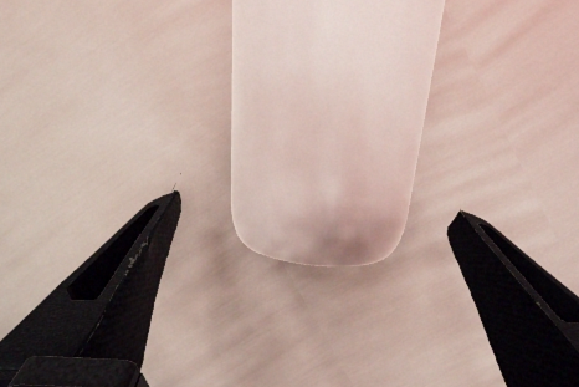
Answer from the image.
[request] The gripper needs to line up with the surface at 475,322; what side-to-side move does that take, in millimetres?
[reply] Right: 87 millimeters.
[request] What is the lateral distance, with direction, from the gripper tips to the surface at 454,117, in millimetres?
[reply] Right: 69 millimeters.
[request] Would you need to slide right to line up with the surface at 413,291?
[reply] Yes.
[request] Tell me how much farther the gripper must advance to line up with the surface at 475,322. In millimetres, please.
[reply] Approx. 10 millimeters.
